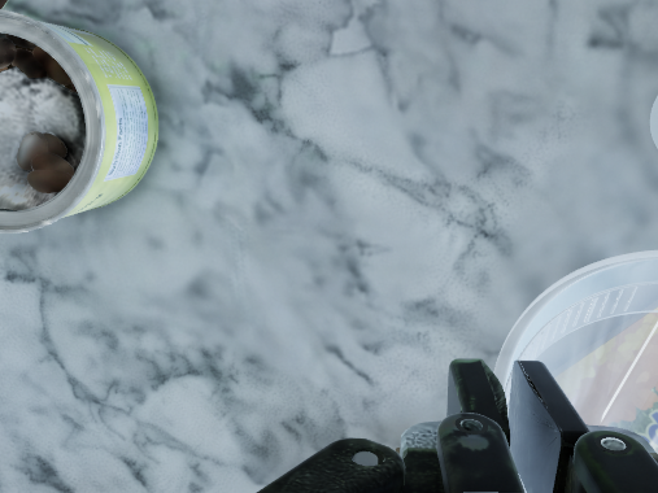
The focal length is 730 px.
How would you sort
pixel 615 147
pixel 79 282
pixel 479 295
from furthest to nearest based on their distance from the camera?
pixel 79 282, pixel 479 295, pixel 615 147

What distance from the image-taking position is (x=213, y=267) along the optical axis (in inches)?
14.04

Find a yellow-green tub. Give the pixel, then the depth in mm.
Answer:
(109, 173), 308 mm

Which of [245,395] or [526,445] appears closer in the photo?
[526,445]

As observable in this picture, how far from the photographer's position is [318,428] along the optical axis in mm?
365

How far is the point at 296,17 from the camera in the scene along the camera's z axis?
0.329 meters

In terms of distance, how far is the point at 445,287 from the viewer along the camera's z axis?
34.3 cm

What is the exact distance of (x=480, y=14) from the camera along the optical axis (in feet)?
1.045

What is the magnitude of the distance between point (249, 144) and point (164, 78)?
4.9 cm

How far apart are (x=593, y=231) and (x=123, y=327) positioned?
231 mm

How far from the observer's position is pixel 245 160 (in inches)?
13.56

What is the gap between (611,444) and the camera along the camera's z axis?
0.389ft

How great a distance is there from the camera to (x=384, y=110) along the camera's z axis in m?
0.332

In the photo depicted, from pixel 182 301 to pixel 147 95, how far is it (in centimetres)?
9.9

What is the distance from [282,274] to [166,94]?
3.91 inches

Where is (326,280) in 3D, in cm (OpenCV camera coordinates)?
(-0.1, 1.7, 35.0)

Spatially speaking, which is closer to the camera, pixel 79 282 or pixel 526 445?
pixel 526 445

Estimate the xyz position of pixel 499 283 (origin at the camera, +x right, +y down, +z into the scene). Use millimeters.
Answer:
(80, 17, 340)
